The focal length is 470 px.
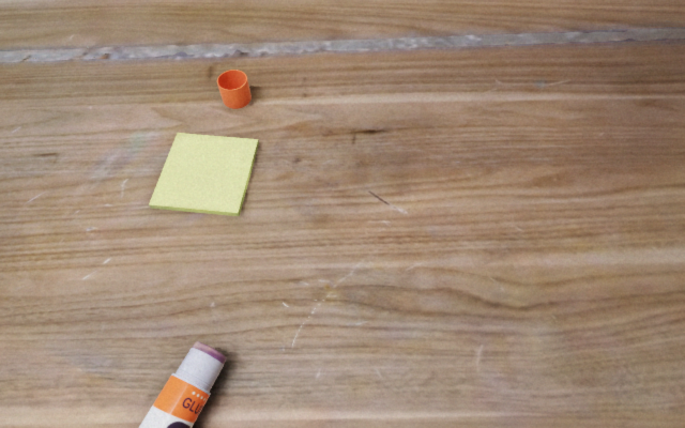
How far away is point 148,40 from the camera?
0.501 m

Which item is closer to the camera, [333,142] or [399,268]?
[399,268]

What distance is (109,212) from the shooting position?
1.260ft

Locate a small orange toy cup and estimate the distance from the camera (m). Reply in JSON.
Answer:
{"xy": [239, 94], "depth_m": 0.431}

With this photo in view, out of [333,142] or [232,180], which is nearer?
[232,180]

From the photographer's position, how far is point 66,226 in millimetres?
377

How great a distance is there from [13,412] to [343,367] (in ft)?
0.707

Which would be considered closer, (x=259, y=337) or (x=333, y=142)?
(x=259, y=337)

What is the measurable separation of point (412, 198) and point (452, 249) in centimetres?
5.5

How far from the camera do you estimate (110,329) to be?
331mm

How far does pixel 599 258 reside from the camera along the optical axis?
0.358 m

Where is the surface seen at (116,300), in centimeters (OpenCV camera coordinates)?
(-16.7, 6.3, 34.3)

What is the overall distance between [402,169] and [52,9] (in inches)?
17.67

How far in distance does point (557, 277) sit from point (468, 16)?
0.317 meters

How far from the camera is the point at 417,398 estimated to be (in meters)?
0.305

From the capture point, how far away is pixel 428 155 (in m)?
0.413

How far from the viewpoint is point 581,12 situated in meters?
0.521

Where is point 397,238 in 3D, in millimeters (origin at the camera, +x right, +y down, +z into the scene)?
(44, 19, 369)
